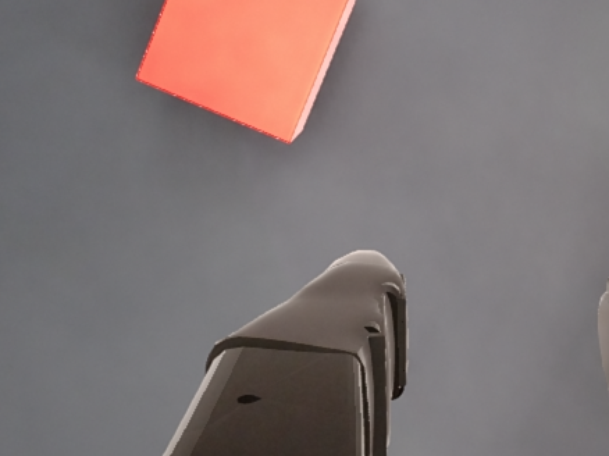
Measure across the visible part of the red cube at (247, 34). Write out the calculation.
True span ≈ 3.0 cm
Opposite edges: (165, 0), (327, 68)
Span in pixels = √((327 - 165)² + (68 - 0)²) = 176 px
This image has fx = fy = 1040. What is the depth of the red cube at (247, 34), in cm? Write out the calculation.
Depth = focal length × true span / span in pixels = 1040 × 3.0 / 176 = 17.7 cm
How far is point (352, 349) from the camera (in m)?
0.084
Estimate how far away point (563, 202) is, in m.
0.222
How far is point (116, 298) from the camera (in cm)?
22.1
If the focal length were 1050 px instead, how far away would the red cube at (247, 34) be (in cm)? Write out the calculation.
Depth = focal length × true span / span in pixels = 1050 × 3.0 / 176 = 17.9 cm
